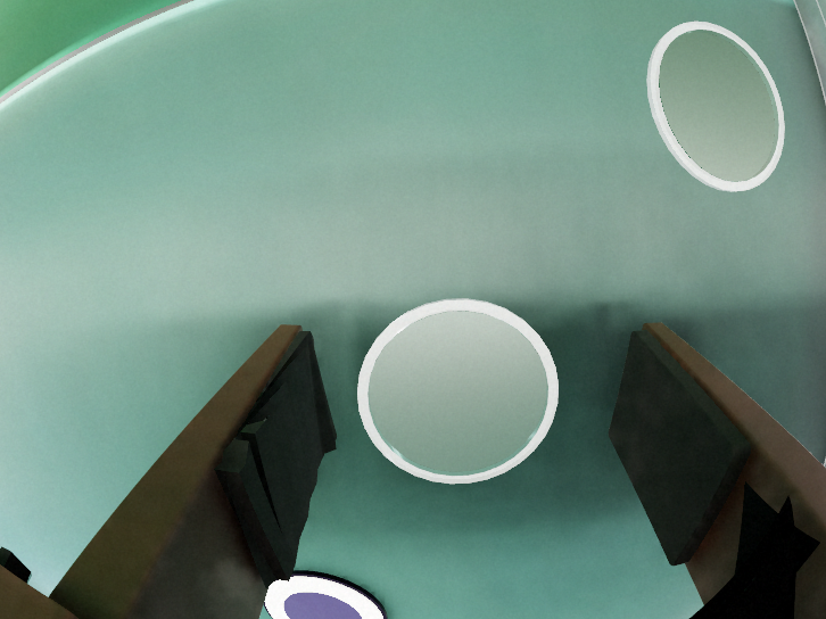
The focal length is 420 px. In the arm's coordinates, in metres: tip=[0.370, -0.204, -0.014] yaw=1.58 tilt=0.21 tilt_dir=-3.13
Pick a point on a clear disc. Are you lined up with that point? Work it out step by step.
Clear disc: pixel (487, 385)
Going straight down, the gripper lands at: (470, 365)
Gap right in the picture ≈ 0.004 m
Gap up in the picture ≈ -0.004 m
Picture right, in the arm's axes = (cos(yaw), sin(yaw)) = (cos(1.58), sin(1.58)) = (-0.009, 1.000)
Picture up, in the arm's axes = (-sin(yaw), cos(yaw)) = (-1.000, -0.009)
Move = gap right × picture right + gap up × picture up = 0.004 × (-0.009, 1.000) + (-0.004) × (-1.000, -0.009) = (0.004, 0.004) m
Goal = tip + move = (0.370, -0.204) + (0.004, 0.004) = (0.374, -0.200) m
Distance to move = √(0.004² + 0.004²) = 0.006 m
Lined up (within 0.02 m)? 0.006 < 0.02, so yes
